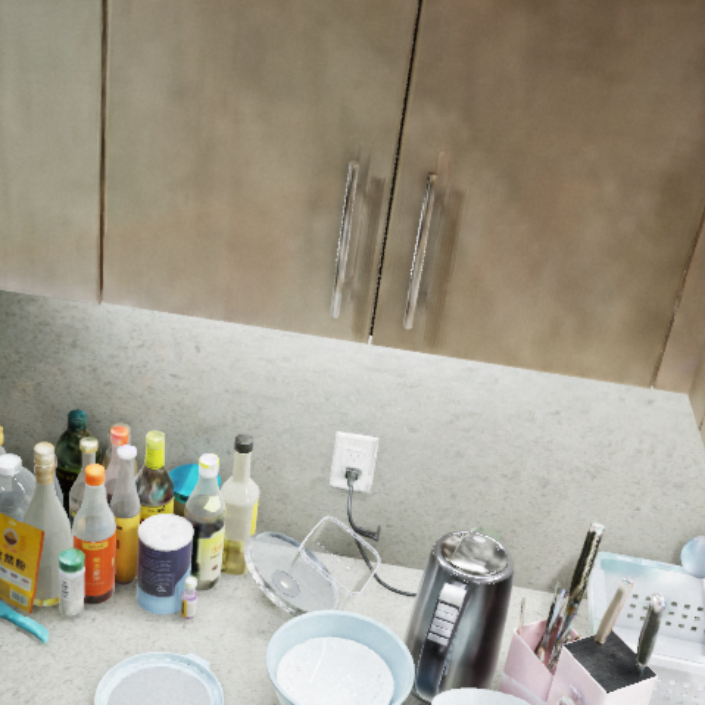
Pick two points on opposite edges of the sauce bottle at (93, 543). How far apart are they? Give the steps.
Real span ≈ 6.9 cm
Opposite edges: (72, 543), (116, 543)
Span in pixels = 116 − 72 = 44 px
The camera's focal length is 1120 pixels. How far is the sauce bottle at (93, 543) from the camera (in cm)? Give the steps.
Depth = focal length × real span / span in pixels = 1120 × 6.9 / 44 = 175.6 cm
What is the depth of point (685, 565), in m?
1.84
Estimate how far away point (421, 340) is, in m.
1.45
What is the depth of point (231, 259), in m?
1.44
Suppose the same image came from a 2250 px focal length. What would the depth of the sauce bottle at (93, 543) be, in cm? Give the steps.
Depth = focal length × real span / span in pixels = 2250 × 6.9 / 44 = 352.8 cm
